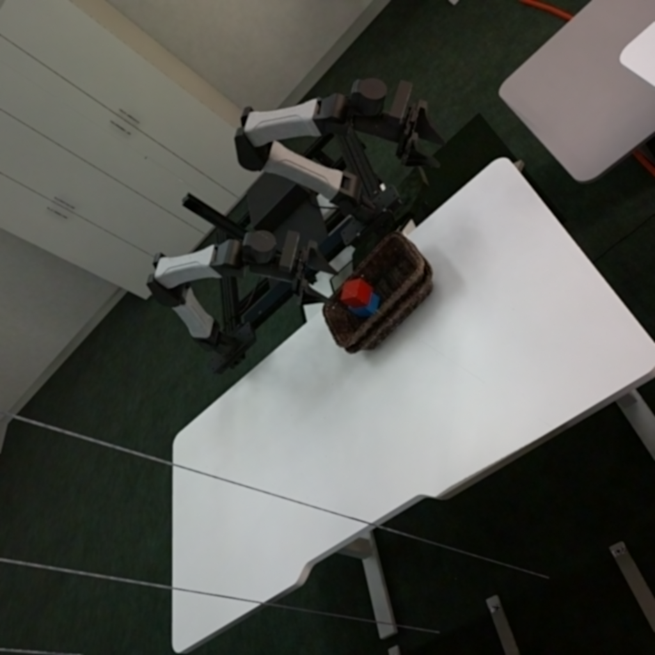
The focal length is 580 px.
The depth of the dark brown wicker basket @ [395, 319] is 1.41 meters.
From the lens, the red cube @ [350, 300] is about 1.40 meters away.
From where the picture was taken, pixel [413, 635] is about 1.90 meters away.
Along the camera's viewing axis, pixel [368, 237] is 2.10 meters out.
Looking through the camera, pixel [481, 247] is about 1.36 meters away.
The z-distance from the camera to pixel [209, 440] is 1.85 meters.
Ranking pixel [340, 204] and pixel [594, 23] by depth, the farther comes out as pixel [594, 23].
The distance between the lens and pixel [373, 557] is 2.10 meters.
